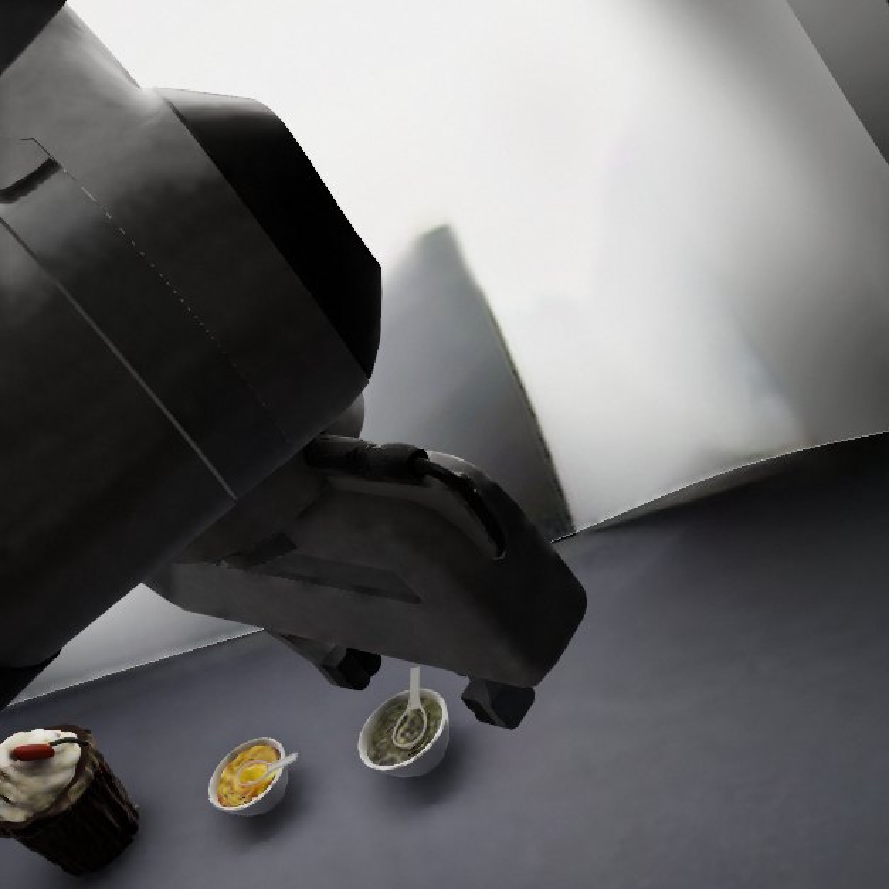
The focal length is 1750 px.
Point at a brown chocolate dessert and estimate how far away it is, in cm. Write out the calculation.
Position in the image: (75, 787)
Opposite edges: (69, 724), (69, 873)
Apparent span = 873 - 724 = 149 px
Real span ≈ 6.8 cm
Depth = focal length × real span / apparent span = 1750 × 6.8 / 149 = 79.9 cm
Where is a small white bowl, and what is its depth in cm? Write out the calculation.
Position in the image: (416, 715)
Opposite edges: (378, 770), (442, 697)
Apparent span = √((442 - 378)² + (770 - 697)²) = 97 px
Real span ≈ 4.1 cm
Depth = focal length × real span / apparent span = 1750 × 4.1 / 97 = 74.0 cm
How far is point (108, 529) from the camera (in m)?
0.41
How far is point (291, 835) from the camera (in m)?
0.77
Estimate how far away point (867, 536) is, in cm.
73.3
